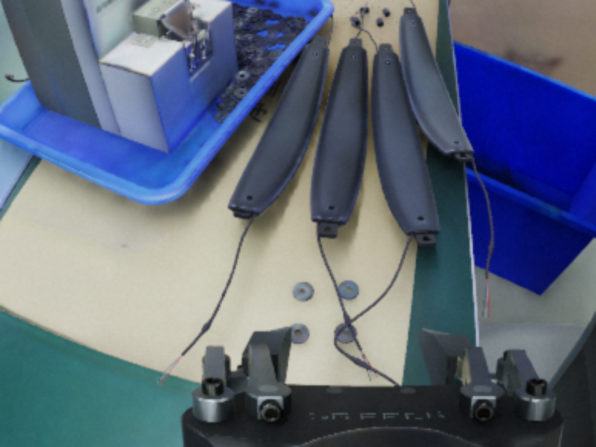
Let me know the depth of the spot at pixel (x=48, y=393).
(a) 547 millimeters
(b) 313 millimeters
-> b
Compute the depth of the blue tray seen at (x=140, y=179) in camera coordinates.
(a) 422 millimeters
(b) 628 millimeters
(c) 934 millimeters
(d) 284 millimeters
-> a
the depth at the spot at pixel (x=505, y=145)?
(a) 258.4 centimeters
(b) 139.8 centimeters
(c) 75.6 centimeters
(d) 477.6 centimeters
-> b
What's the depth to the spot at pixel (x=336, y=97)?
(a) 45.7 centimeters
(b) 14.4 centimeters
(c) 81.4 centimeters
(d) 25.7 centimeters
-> a
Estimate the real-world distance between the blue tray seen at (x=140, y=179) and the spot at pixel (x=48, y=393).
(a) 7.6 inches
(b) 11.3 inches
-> a
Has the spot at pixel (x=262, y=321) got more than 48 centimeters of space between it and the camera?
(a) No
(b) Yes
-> a
